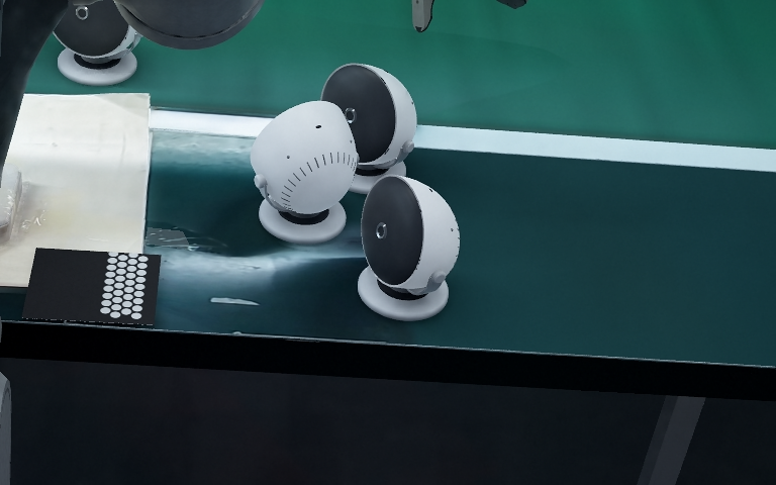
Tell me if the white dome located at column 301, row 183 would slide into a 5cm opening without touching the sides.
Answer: No
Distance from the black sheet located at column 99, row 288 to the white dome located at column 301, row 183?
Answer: 24cm
